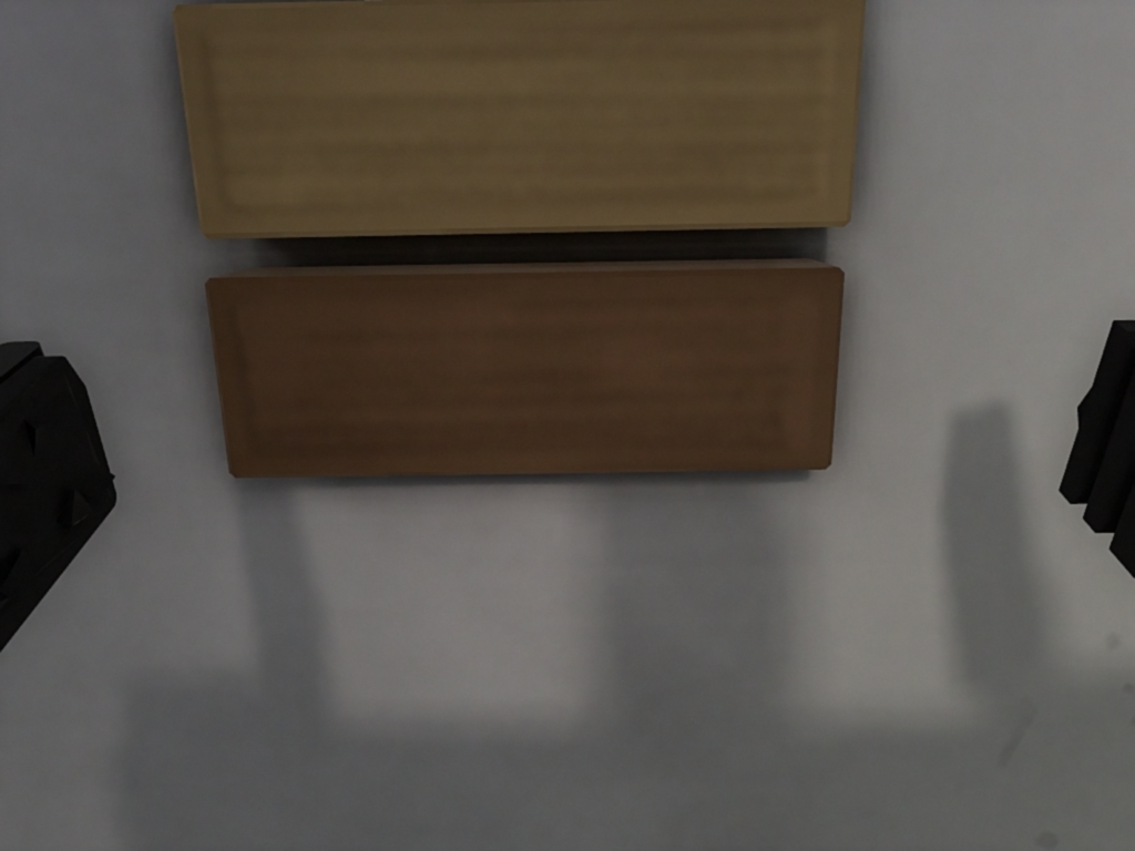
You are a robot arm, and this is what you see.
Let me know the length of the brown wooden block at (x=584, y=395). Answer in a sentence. Based on the photo, the length of the brown wooden block at (x=584, y=395) is estimated at 66 millimetres.
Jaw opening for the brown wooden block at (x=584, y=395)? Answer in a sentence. For the brown wooden block at (x=584, y=395), the width is 23 millimetres.
